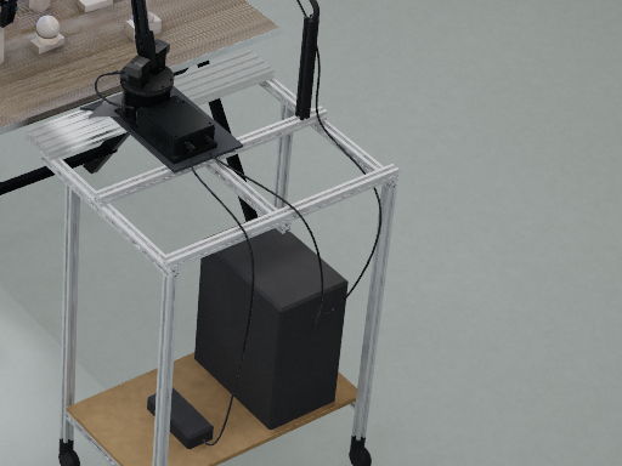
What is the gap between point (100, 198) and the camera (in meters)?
4.321

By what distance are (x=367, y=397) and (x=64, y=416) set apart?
0.579 meters

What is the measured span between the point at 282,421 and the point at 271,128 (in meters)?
0.573

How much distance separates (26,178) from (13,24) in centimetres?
67.9

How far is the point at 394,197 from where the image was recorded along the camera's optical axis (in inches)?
176.78

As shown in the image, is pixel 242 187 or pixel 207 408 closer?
pixel 242 187

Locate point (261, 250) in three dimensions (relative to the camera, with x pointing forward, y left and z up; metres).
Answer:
(4.646, 0.092, -0.033)

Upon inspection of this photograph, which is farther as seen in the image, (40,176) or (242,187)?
(40,176)

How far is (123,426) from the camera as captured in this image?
184.21 inches

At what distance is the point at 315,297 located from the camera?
455.6 centimetres

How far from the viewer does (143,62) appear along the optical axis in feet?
14.491

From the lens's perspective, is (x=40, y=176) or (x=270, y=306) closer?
(x=270, y=306)

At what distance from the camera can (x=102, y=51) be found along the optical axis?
4.685m

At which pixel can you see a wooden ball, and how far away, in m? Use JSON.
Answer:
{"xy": [51, 24], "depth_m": 4.638}

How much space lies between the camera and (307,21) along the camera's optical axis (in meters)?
4.433

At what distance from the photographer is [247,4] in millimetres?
4854

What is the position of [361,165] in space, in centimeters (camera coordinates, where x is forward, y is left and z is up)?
(451.3, -9.1, 12.2)

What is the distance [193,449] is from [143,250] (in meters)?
0.535
